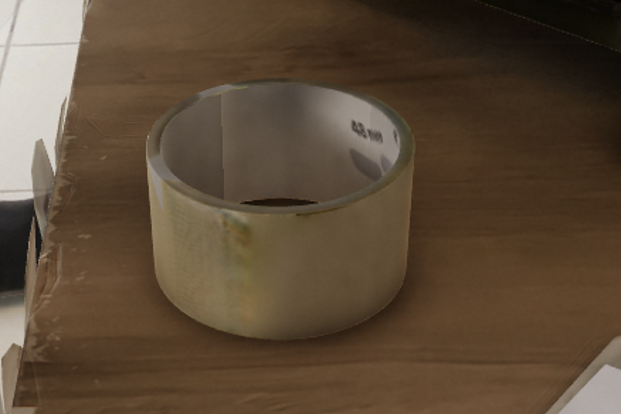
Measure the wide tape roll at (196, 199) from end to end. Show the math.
True size ≈ 8.5 cm
Edge pixels: (150, 209), (411, 209)
Apparent size = 411 - 150 = 261 px
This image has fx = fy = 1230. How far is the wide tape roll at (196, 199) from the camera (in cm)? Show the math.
Depth = focal length · true size / apparent size = 1230 · 8.5 / 261 = 40.1 cm
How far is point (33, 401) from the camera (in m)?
0.39
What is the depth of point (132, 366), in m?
0.40
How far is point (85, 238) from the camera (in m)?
0.46
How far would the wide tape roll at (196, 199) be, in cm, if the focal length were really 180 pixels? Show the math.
Depth = focal length · true size / apparent size = 180 · 8.5 / 261 = 5.9 cm
